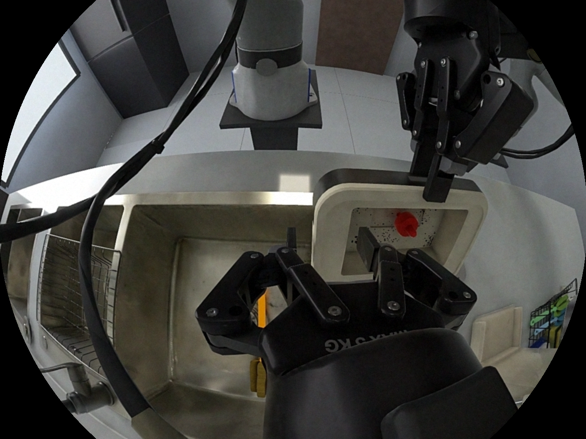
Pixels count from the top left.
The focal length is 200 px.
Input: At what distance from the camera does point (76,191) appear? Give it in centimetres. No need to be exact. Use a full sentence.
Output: The distance between the lens and point (76,191) is 30 cm.
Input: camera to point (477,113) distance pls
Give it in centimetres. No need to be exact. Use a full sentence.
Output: Looking through the camera, point (477,113) is about 6 cm away.
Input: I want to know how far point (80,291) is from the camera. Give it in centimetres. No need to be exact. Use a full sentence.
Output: The z-distance from the camera to point (80,291) is 34 cm.
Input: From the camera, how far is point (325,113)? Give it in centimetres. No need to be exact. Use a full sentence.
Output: In camera coordinates, point (325,113) has a depth of 153 cm.
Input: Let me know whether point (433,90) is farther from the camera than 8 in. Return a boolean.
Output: False
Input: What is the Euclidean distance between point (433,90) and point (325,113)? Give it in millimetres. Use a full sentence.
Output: Taking depth into account, point (433,90) and point (325,113) are 1651 mm apart.
